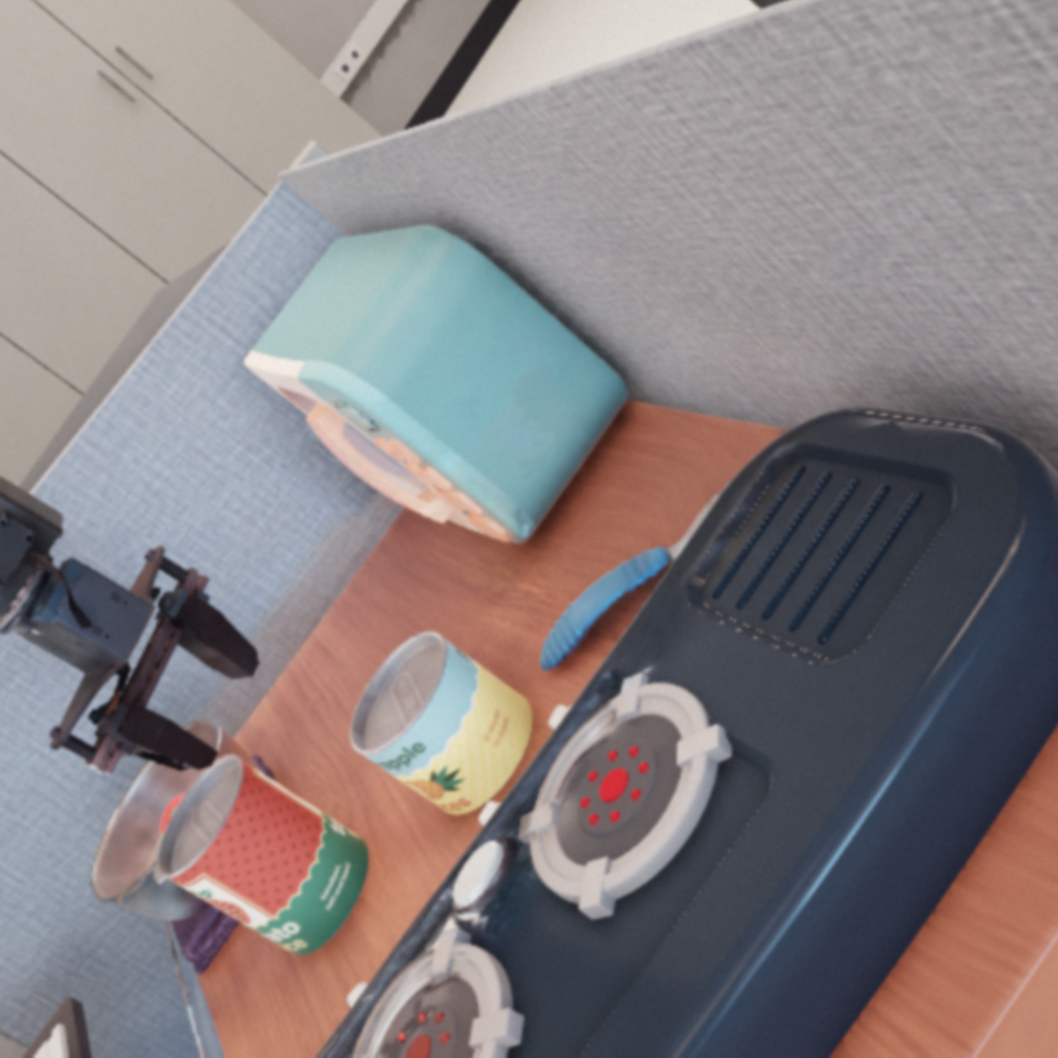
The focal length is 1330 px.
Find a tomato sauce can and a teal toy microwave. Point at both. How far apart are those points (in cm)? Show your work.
Tomato sauce can: pixel (262, 851), depth ≈ 62.1 cm
Teal toy microwave: pixel (487, 454), depth ≈ 68.2 cm
Gap across the image ≈ 21.6 cm
Depth gap = 68.2 − 62.1 = 6.1 cm
Distance = √(gap across the image² + depth gap²) = √(21.6² + 6.1²) = 22.4 cm
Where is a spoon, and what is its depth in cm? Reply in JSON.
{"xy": [637, 570], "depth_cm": 59.6}
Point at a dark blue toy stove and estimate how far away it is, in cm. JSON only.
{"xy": [748, 702], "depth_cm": 43.1}
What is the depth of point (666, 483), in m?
0.651
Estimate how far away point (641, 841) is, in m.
0.430
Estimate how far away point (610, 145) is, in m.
0.470
